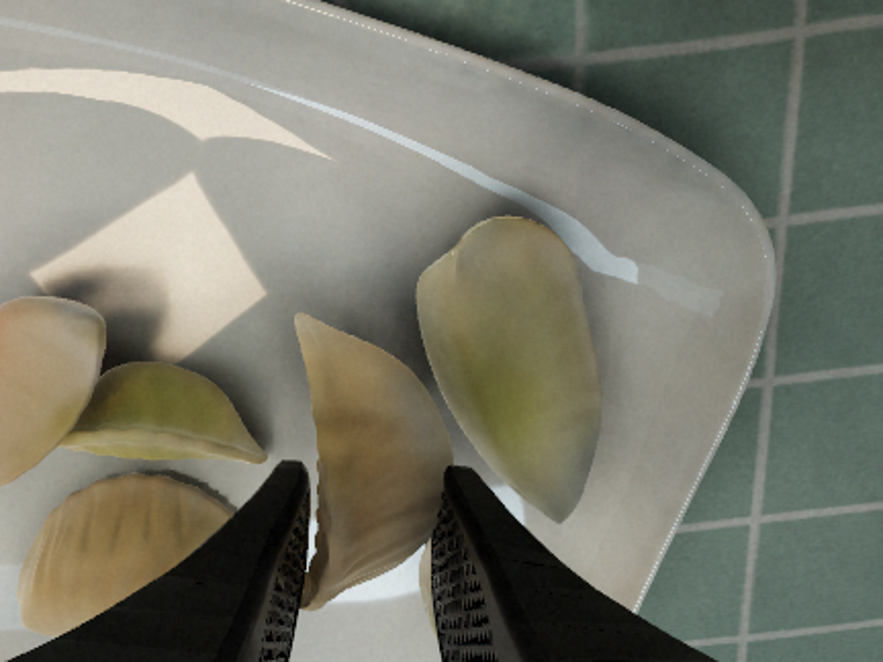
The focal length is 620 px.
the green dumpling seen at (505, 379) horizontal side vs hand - Right.
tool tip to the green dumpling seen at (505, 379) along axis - 0.007 meters.
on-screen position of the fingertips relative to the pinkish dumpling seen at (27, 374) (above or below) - Below.
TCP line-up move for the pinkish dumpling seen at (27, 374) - 0.064 meters left / 0.025 meters up.
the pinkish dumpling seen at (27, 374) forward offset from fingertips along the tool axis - 0.006 meters.
